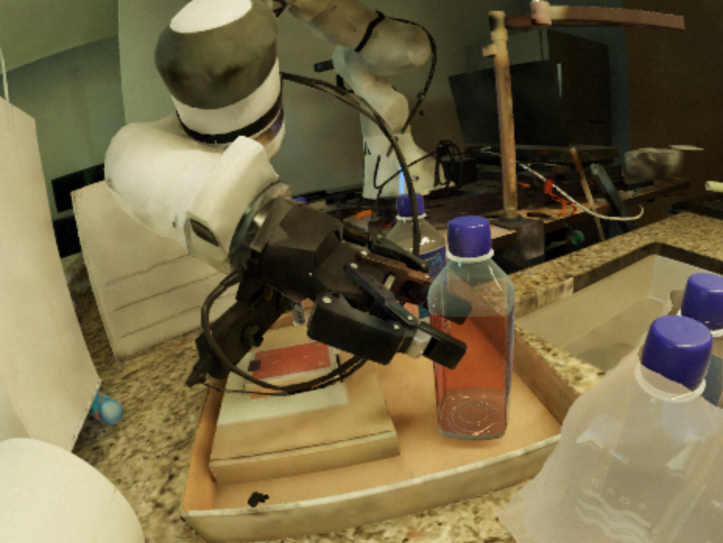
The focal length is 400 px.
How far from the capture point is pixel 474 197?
2.497 ft

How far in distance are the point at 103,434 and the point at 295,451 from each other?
0.265 m

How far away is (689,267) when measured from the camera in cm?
63.0

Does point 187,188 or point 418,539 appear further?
point 187,188

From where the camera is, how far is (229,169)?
0.231 metres

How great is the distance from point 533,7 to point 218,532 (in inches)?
28.51

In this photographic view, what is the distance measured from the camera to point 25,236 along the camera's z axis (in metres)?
0.298

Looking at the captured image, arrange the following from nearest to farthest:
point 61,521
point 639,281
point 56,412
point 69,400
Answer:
point 61,521 → point 56,412 → point 69,400 → point 639,281

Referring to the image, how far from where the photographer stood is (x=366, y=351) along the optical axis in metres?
0.249

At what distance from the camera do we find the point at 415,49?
70.9 centimetres

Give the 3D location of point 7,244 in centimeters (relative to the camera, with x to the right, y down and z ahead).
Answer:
(-31.7, -2.6, 25.3)

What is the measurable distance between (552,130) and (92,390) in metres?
1.053

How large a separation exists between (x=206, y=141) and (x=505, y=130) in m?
0.543

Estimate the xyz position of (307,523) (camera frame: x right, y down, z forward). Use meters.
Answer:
(-0.043, 0.175, 0.238)

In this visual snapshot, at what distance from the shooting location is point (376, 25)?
0.693 meters

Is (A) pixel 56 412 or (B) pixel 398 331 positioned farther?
(A) pixel 56 412

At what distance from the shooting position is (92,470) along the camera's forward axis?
0.187m

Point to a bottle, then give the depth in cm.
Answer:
(469,305), 24.9 cm
